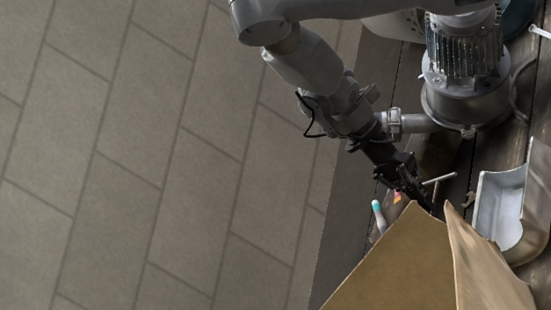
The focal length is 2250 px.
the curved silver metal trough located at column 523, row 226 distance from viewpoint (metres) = 3.82
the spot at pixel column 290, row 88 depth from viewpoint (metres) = 5.72
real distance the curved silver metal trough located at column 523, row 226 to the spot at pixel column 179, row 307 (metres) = 1.53
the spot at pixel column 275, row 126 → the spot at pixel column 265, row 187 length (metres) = 0.19
